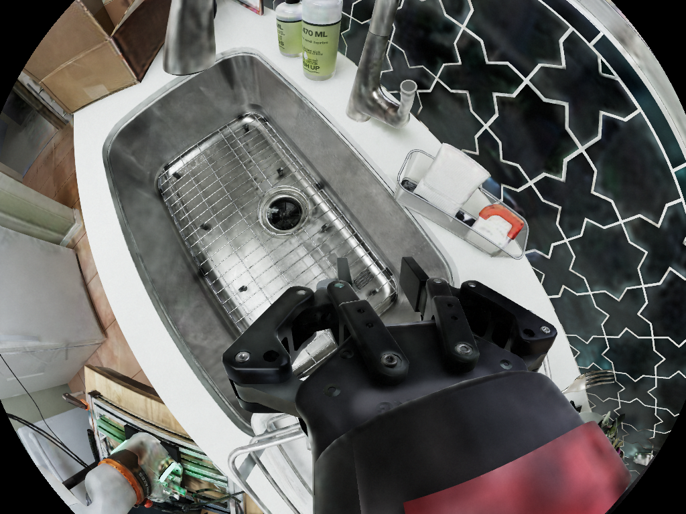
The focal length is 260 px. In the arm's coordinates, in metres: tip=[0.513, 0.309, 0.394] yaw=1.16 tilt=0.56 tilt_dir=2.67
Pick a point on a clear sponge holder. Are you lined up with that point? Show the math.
Clear sponge holder: at (408, 183)
Going straight down, the gripper lands at: (334, 292)
Gap right in the image ≈ 0.105 m
Gap up in the image ≈ 0.158 m
Image right, in the arm's axes = (cos(yaw), sin(yaw)) = (cos(1.16), sin(1.16)) = (0.399, 0.917)
Image up, in the arm's axes = (-sin(yaw), cos(yaw)) = (-0.917, 0.399)
Move = gap right × image right + gap up × image up = 0.105 × (0.399, 0.917) + 0.158 × (-0.917, 0.399) = (-0.103, 0.159) m
Target = tip + move = (0.513, 0.309) + (-0.103, 0.159) = (0.410, 0.468) m
Length of the move = √((-0.103)² + 0.159²) = 0.189 m
Lined up (within 0.02 m)? 0.189 ≥ 0.02, so no
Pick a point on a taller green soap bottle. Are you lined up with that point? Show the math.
Taller green soap bottle: at (323, 65)
Going straight down, the gripper lands at: (334, 292)
Gap right in the image ≈ -0.035 m
Gap up in the image ≈ 0.382 m
Image right, in the arm's axes = (cos(yaw), sin(yaw)) = (cos(1.16), sin(1.16)) = (0.399, 0.917)
Image up, in the arm's axes = (-sin(yaw), cos(yaw)) = (-0.917, 0.399)
Move = gap right × image right + gap up × image up = -0.035 × (0.399, 0.917) + 0.382 × (-0.917, 0.399) = (-0.364, 0.120) m
Target = tip + move = (0.513, 0.309) + (-0.364, 0.120) = (0.149, 0.429) m
Length of the move = √((-0.364)² + 0.120²) = 0.383 m
Lined up (within 0.02 m)? 0.383 ≥ 0.02, so no
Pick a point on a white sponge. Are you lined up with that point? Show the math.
White sponge: at (455, 175)
Going straight down, the gripper lands at: (334, 292)
Gap right in the image ≈ 0.143 m
Gap up in the image ≈ 0.135 m
Image right, in the arm's axes = (cos(yaw), sin(yaw)) = (cos(1.16), sin(1.16)) = (0.399, 0.917)
Image up, in the arm's axes = (-sin(yaw), cos(yaw)) = (-0.917, 0.399)
Move = gap right × image right + gap up × image up = 0.143 × (0.399, 0.917) + 0.135 × (-0.917, 0.399) = (-0.067, 0.185) m
Target = tip + move = (0.513, 0.309) + (-0.067, 0.185) = (0.446, 0.494) m
Length of the move = √((-0.067)² + 0.185²) = 0.197 m
Lined up (within 0.02 m)? 0.197 ≥ 0.02, so no
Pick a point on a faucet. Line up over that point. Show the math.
Faucet: at (368, 96)
Going straight down, the gripper lands at: (334, 292)
Gap right in the image ≈ 0.034 m
Gap up in the image ≈ 0.272 m
Image right, in the arm's axes = (cos(yaw), sin(yaw)) = (cos(1.16), sin(1.16)) = (0.399, 0.917)
Image up, in the arm's axes = (-sin(yaw), cos(yaw)) = (-0.917, 0.399)
Move = gap right × image right + gap up × image up = 0.034 × (0.399, 0.917) + 0.272 × (-0.917, 0.399) = (-0.236, 0.140) m
Target = tip + move = (0.513, 0.309) + (-0.236, 0.140) = (0.277, 0.449) m
Length of the move = √((-0.236)² + 0.140²) = 0.274 m
Lined up to begin with (within 0.02 m)? 0.274 ≥ 0.02, so no
